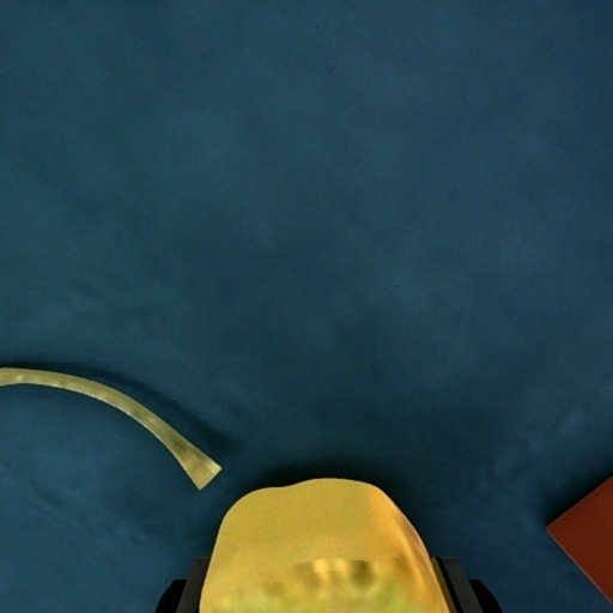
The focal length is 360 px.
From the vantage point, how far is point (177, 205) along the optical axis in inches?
4.08

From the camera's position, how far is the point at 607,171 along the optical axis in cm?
10.2

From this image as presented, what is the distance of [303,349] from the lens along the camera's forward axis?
4.46 inches

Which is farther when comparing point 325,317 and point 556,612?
point 556,612

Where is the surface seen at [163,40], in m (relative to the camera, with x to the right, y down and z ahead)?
(-0.038, -0.070, 0.095)

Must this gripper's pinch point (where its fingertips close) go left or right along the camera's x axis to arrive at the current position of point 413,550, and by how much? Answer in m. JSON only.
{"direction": "right", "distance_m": 0.022}

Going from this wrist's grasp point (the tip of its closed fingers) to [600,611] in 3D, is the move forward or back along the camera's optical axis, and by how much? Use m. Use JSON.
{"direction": "forward", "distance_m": 0.026}

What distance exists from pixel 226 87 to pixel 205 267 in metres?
0.049

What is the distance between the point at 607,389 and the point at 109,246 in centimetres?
16.3

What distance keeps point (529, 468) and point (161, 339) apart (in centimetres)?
13.0

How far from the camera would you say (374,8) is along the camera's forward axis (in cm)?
9.3

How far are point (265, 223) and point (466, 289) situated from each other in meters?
0.064

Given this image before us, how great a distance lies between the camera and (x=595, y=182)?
4.05 inches

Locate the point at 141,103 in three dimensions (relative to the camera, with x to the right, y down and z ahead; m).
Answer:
(-0.045, -0.055, 0.098)

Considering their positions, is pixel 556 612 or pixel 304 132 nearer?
pixel 304 132

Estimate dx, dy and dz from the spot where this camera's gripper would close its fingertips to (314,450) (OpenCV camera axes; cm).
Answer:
(-0.3, -3.6, 1.1)

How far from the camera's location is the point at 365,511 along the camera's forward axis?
3.77 inches

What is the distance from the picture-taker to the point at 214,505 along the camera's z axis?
0.126 meters

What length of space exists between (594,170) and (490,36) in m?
0.047

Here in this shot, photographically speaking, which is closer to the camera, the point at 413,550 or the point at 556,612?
the point at 413,550

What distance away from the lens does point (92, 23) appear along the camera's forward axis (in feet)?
0.308

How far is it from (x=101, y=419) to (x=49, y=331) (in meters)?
0.033

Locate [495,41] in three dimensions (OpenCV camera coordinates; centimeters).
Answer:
(5.0, -7.0, 9.5)

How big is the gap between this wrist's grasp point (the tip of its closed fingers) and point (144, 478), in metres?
0.068

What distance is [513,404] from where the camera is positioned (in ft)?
0.386
